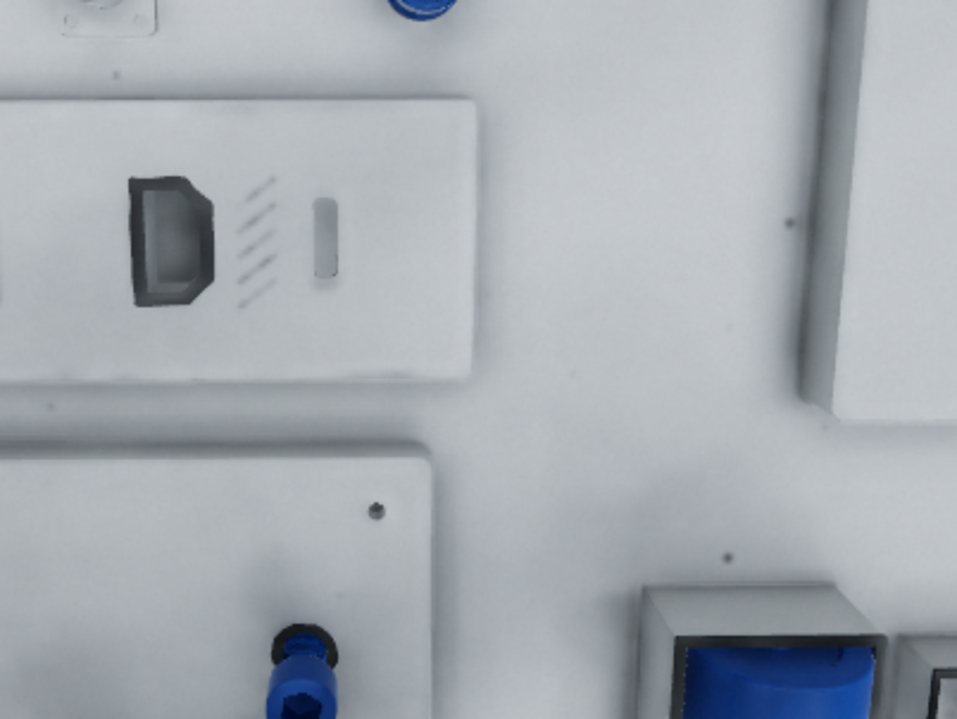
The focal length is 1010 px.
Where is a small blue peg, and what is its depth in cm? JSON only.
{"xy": [310, 696], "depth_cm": 18.1}
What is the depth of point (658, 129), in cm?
18.5
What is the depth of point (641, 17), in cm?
18.2
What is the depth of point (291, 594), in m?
0.192
